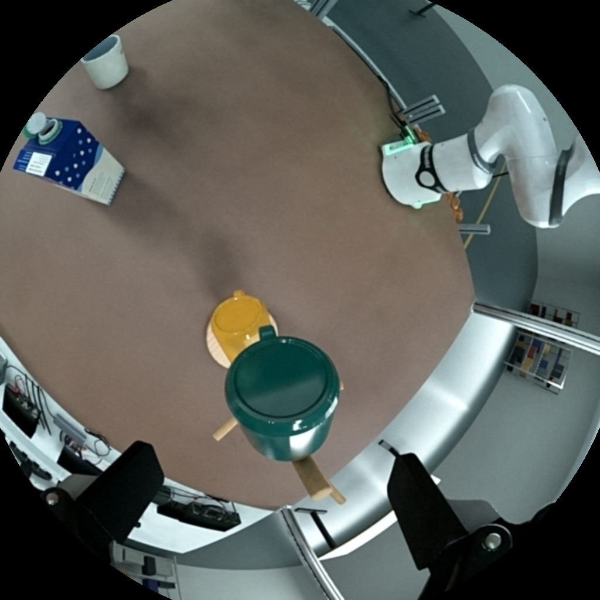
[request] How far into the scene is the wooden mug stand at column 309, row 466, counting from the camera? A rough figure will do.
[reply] Approximately 13 cm.
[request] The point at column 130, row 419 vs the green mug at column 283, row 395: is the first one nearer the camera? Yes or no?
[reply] No.
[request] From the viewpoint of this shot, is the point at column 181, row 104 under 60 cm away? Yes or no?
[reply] Yes.
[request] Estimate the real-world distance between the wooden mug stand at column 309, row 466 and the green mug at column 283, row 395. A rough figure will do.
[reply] Approximately 8 cm.
